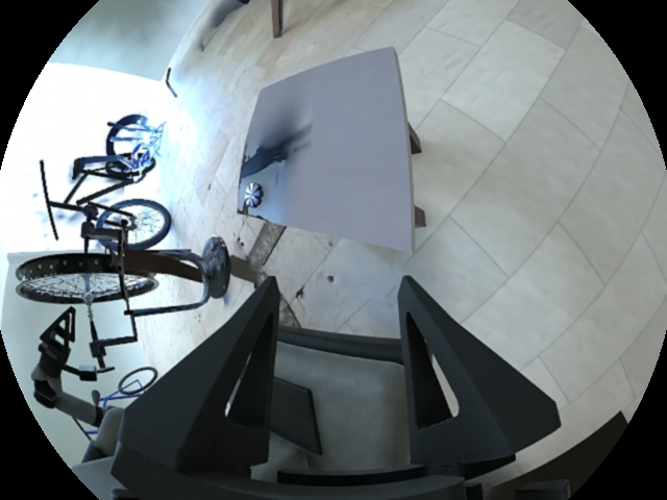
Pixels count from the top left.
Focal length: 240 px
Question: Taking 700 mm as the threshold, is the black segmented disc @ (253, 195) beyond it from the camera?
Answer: no

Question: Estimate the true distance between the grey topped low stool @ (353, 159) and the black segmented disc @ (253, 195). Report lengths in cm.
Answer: ~14.7 cm

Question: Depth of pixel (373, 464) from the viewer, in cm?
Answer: ~24.4 cm

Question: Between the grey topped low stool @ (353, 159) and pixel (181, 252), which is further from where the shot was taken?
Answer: pixel (181, 252)

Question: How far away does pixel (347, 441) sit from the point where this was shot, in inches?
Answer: ~10.6 in

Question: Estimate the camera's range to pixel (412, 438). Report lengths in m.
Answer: ~0.070 m

